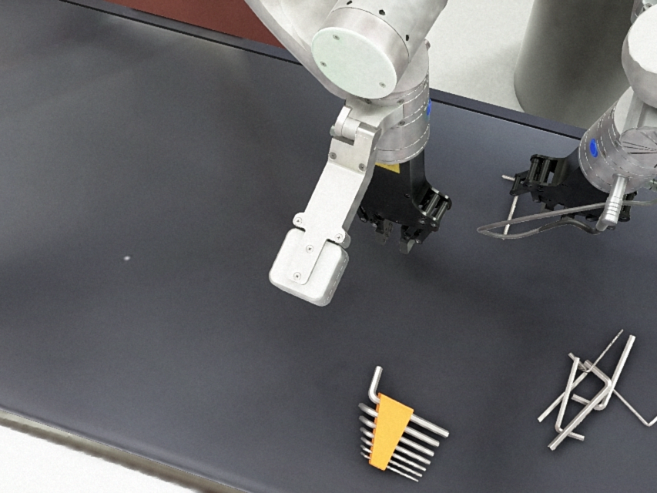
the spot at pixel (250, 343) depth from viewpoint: 934 mm
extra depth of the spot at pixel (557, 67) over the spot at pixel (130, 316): 335 mm
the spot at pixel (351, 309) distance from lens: 936 mm
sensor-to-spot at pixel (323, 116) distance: 981 mm
